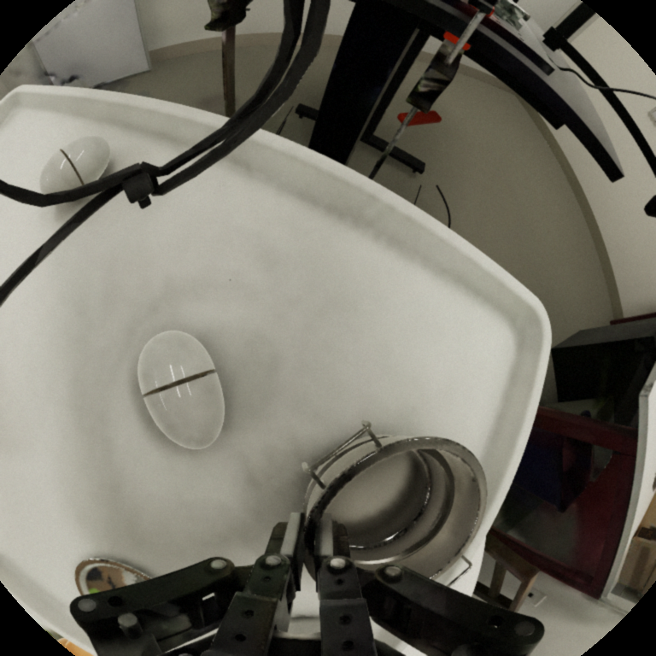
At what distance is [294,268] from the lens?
0.547 ft

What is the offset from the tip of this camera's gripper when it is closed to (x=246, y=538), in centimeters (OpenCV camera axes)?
(-4.3, 3.2, 2.2)

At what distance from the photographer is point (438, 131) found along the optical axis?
3.956 feet

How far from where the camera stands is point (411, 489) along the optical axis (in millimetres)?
155

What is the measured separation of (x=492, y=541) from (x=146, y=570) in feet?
2.373

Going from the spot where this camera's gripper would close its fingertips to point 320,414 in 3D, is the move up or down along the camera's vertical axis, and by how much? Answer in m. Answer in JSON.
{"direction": "up", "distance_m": 0.048}

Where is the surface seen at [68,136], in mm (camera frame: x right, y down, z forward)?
(-230, -170, 135)

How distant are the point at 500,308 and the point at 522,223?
5.019 ft

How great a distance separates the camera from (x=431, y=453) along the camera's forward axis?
136 mm

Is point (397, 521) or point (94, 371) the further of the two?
point (397, 521)

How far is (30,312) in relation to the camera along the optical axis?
4.72 inches

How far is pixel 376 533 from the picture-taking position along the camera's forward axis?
0.483 feet

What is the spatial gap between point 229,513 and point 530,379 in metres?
0.228

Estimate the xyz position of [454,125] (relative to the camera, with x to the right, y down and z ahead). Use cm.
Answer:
(73.7, -117.4, 125.4)

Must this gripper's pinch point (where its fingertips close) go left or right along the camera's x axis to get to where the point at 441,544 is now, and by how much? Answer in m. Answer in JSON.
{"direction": "right", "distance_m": 0.074}

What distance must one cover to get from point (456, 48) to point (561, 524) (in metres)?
1.608

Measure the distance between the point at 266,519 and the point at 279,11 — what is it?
77.04 inches

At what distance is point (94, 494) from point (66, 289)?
0.442ft

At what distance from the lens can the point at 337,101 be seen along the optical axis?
292mm

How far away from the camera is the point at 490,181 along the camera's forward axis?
1.241 m

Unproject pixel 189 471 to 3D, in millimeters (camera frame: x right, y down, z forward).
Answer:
(-80, 83, 137)

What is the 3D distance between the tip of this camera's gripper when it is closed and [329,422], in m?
0.062

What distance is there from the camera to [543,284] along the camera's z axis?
48.54 inches

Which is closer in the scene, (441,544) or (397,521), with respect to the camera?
(441,544)
